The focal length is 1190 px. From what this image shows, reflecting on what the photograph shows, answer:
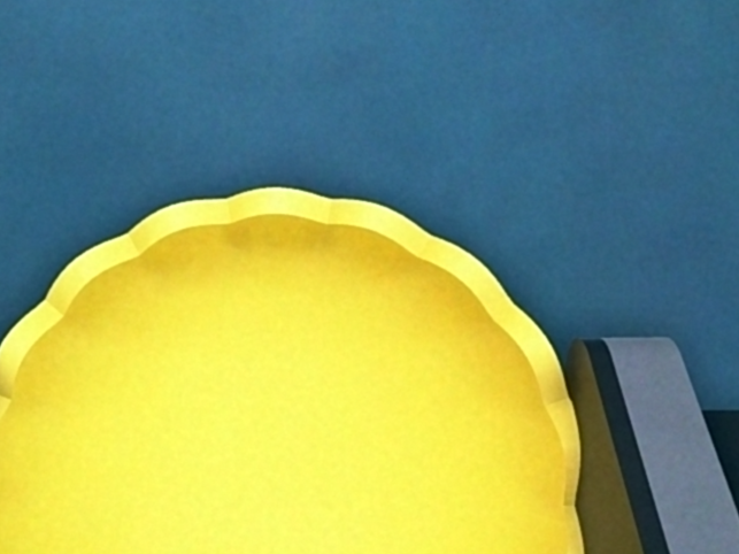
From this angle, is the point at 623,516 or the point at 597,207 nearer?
the point at 623,516

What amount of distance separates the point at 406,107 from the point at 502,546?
0.041 m

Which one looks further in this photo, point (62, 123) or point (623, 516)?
point (62, 123)

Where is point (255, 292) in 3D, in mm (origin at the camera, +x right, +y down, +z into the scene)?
(-10, 1, 101)

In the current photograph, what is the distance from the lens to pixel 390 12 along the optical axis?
4.46 inches

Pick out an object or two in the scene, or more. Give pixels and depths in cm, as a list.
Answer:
- yellow small bowl (397, 429): 10.4 cm

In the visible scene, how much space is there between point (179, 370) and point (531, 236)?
0.035m

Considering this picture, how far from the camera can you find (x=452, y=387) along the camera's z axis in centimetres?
10.1

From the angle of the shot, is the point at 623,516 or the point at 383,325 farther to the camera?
the point at 383,325

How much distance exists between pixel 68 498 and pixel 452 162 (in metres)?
0.046

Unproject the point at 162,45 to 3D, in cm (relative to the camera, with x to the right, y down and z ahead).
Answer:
(-2.0, -2.2, 11.2)

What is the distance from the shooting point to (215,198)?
11.0cm

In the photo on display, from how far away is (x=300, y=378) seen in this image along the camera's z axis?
0.343 ft

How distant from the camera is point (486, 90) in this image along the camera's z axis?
113mm

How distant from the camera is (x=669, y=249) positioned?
11.2 centimetres

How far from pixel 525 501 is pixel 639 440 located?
0.019 meters

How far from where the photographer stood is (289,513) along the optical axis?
0.105m

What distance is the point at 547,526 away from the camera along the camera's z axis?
9.3cm
